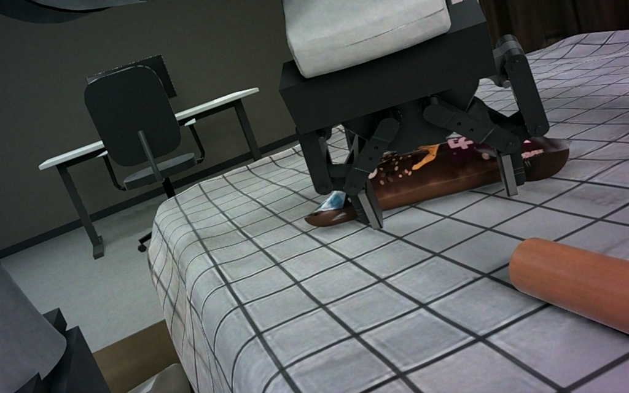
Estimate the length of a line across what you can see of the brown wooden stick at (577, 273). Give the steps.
Physical span ≈ 2.5 cm
Edges: (564, 308), (587, 250)
Span in the image = √((587 - 564)² + (308 - 250)²) = 62 px
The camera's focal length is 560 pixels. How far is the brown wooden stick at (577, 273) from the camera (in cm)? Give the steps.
Distance = focal length · physical span / span in the image = 560 · 2.5 / 62 = 22.6 cm
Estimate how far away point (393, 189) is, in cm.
42.7
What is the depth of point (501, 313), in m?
0.249
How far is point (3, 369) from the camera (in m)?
0.316
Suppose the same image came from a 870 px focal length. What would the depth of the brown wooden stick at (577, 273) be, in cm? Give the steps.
Distance = focal length · physical span / span in the image = 870 · 2.5 / 62 = 35.1 cm
